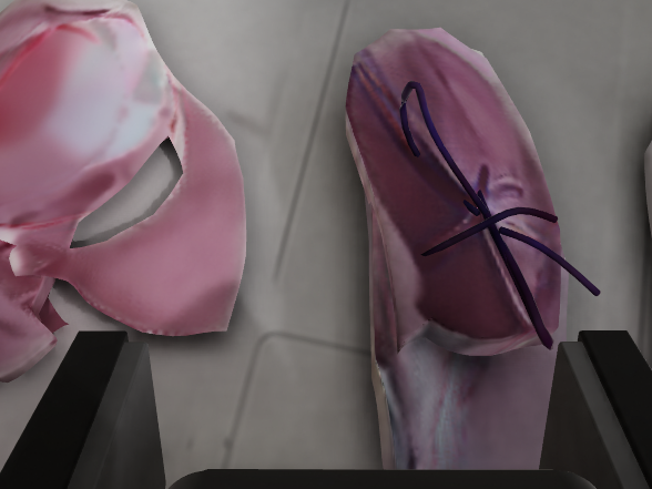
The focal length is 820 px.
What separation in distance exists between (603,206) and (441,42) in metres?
0.059

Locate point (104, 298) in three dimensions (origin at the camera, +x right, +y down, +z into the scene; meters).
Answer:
(-0.050, 0.012, 0.183)

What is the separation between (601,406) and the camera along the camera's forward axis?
9.8 centimetres

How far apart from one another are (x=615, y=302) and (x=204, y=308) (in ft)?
0.324

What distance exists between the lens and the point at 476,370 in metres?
0.180

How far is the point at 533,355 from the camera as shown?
0.579 ft

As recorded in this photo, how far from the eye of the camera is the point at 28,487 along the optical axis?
0.086 meters

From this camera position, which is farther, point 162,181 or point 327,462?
point 162,181

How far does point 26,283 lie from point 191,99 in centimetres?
6.2

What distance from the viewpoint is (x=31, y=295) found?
0.607 feet

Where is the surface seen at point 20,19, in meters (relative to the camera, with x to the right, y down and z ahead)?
(-0.082, -0.061, 0.221)

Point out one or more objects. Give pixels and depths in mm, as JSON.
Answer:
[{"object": "pink fabric scrap", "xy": [84, 128], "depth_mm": 208}]

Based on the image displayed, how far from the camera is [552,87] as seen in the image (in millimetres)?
222

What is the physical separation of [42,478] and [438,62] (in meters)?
0.137

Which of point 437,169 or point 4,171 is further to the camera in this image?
point 4,171

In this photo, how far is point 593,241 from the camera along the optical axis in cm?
20.4

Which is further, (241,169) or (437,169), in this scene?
(241,169)

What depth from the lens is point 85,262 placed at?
0.615ft
